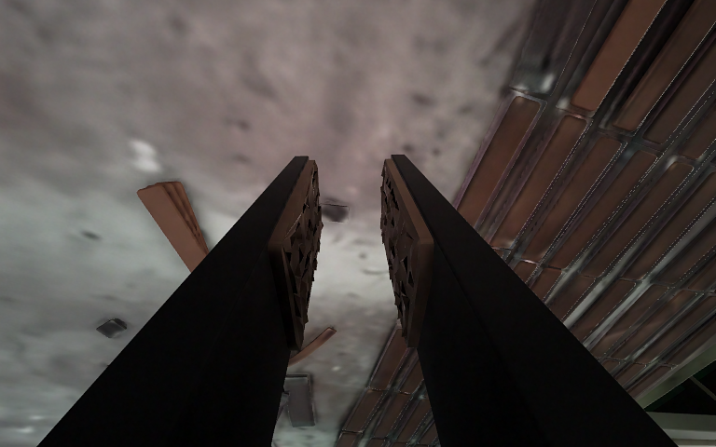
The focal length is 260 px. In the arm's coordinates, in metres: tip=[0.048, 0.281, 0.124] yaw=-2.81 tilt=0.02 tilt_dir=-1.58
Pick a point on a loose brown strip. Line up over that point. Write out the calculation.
Loose brown strip: at (309, 346)
Where the gripper would land: (349, 164)
Offset right in the image: about -0.028 m
Offset up in the image: about -0.116 m
Image right, in the arm's axes = (cos(yaw), sin(yaw)) = (cos(-2.81), sin(-2.81)) = (-0.946, -0.326)
Image up, in the arm's axes = (-sin(yaw), cos(yaw)) = (0.326, -0.946)
Move = offset right * image right + offset up * image up = -0.028 * (-0.946, -0.326) + (-0.116) * (0.326, -0.946) = (-0.011, 0.119) m
Goal = tip + move = (0.048, 0.281) + (-0.011, 0.119) = (0.037, 0.400) m
Distance to move = sqrt((-0.011)^2 + 0.119^2) = 0.120 m
Already lined up (within 0.02 m)? 0.120 >= 0.02, so no
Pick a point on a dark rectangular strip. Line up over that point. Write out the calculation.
Dark rectangular strip: at (297, 406)
Where the gripper would land: (349, 164)
Offset right in the image: about -0.044 m
Offset up in the image: about -0.184 m
Image right, in the arm's axes = (cos(yaw), sin(yaw)) = (cos(-2.81), sin(-2.81)) = (-0.946, -0.326)
Image up, in the arm's axes = (-sin(yaw), cos(yaw)) = (0.326, -0.946)
Move = offset right * image right + offset up * image up = -0.044 * (-0.946, -0.326) + (-0.184) * (0.326, -0.946) = (-0.018, 0.188) m
Goal = tip + move = (0.048, 0.281) + (-0.018, 0.188) = (0.030, 0.469) m
Distance to move = sqrt((-0.018)^2 + 0.188^2) = 0.189 m
Already lined up (within 0.02 m)? 0.189 >= 0.02, so no
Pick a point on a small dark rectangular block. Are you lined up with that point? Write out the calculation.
Small dark rectangular block: at (328, 214)
Where the gripper would land: (349, 164)
Offset right in the image: about -0.011 m
Offset up in the image: about -0.023 m
Image right, in the arm's axes = (cos(yaw), sin(yaw)) = (cos(-2.81), sin(-2.81)) = (-0.946, -0.326)
Image up, in the arm's axes = (-sin(yaw), cos(yaw)) = (0.326, -0.946)
Move = offset right * image right + offset up * image up = -0.011 * (-0.946, -0.326) + (-0.023) * (0.326, -0.946) = (0.003, 0.025) m
Goal = tip + move = (0.048, 0.281) + (0.003, 0.025) = (0.051, 0.306) m
Distance to move = sqrt(0.003^2 + 0.025^2) = 0.025 m
Lined up (within 0.02 m)? 0.025 >= 0.02, so no
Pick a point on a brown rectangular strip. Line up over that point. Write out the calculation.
Brown rectangular strip: at (671, 59)
Where the gripper would land: (349, 164)
Offset right in the image: about 0.122 m
Offset up in the image: about 0.038 m
Image right, in the arm's axes = (cos(yaw), sin(yaw)) = (cos(-2.81), sin(-2.81)) = (-0.946, -0.326)
Image up, in the arm's axes = (-sin(yaw), cos(yaw)) = (0.326, -0.946)
Move = offset right * image right + offset up * image up = 0.122 * (-0.946, -0.326) + 0.038 * (0.326, -0.946) = (-0.103, -0.076) m
Goal = tip + move = (0.048, 0.281) + (-0.103, -0.076) = (-0.055, 0.205) m
Distance to move = sqrt((-0.103)^2 + (-0.076)^2) = 0.128 m
Already lined up (within 0.02 m)? 0.128 >= 0.02, so no
